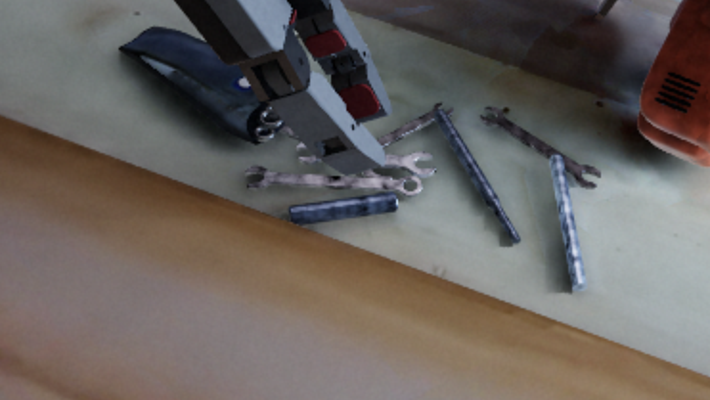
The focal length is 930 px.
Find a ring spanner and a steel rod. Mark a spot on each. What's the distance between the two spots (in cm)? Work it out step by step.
Ring spanner: at (305, 182), depth ≈ 79.1 cm
Steel rod: at (483, 182), depth ≈ 80.6 cm
Difference in the image plane ≈ 15.2 cm
Depth difference = 80.6 - 79.1 = 1.5 cm
Total distance = sqrt(difference in the image plane^2 + depth difference^2) = sqrt(15.2^2 + 1.5^2) = 15.3 cm
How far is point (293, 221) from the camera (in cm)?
75.6
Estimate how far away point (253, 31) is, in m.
0.611
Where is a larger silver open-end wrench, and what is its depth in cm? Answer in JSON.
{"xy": [423, 173], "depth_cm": 80.3}
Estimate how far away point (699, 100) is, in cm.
76.8
